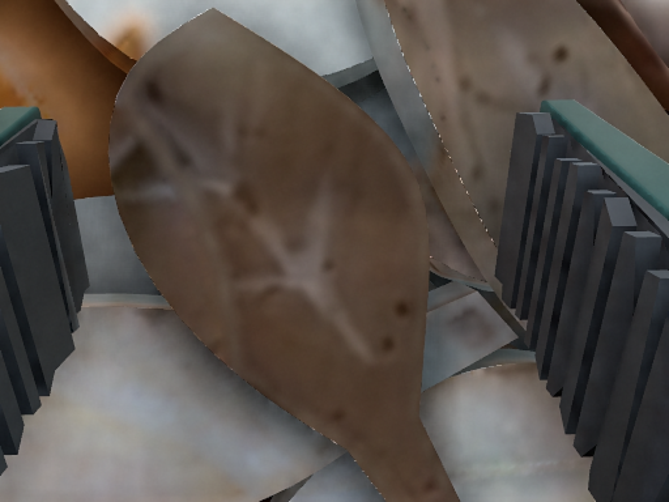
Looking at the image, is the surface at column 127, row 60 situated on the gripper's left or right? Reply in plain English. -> I'm going with left.
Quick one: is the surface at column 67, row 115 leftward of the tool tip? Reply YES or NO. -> YES
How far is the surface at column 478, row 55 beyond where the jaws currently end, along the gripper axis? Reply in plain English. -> Around 2.0cm to go.
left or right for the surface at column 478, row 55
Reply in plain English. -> Right, judging by the image.
